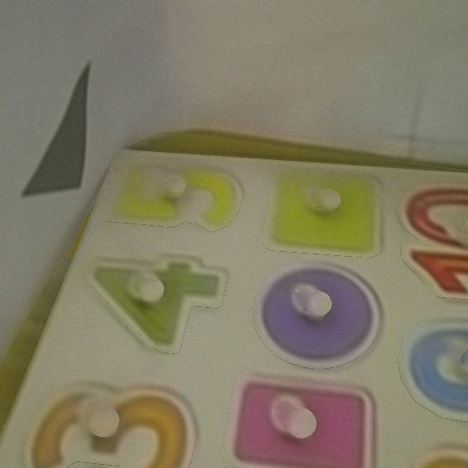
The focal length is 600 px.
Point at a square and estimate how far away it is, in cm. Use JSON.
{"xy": [305, 201], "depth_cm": 29.0}
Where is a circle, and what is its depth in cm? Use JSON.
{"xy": [342, 317], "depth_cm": 24.8}
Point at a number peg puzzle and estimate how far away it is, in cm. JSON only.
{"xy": [128, 358], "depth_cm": 24.1}
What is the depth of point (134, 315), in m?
0.254
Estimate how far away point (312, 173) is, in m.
0.302
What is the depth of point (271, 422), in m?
0.221
